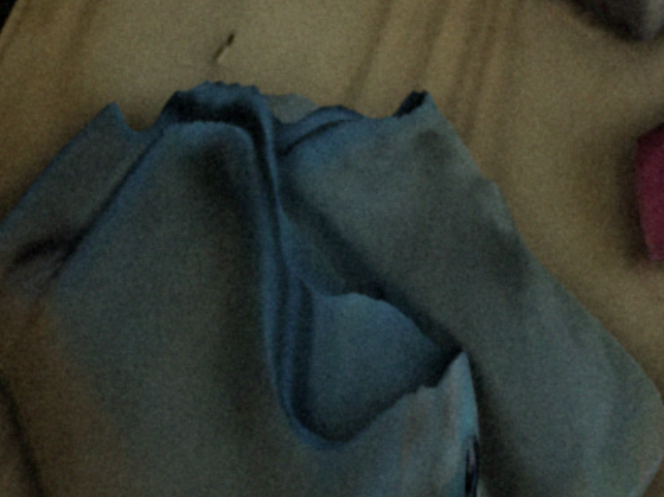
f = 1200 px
<question>whats closer to the camera the spot at (315, 430) or the spot at (649, 186)
Tell me briefly.</question>
<answer>the spot at (315, 430)</answer>
<question>what's the real distance the spot at (356, 467) to the blue cloth at (226, 334)
Measure in m. A rough figure will do. Tell me briefly.</question>
<answer>I get 0.05 m.</answer>
<question>distance from the spot at (216, 135) to the spot at (460, 459), in m? A rough figure will do. Tell me briefly.</question>
<answer>0.12 m or so.</answer>
<question>does the blue cloth at (226, 334) exceed 0.2 m in distance from the camera
Reply YES or NO.</question>
<answer>YES</answer>
<question>the depth at the spot at (460, 459), in m? A rough figure will do. Tell me briefly.</question>
<answer>It's roughly 0.28 m from the lens.</answer>
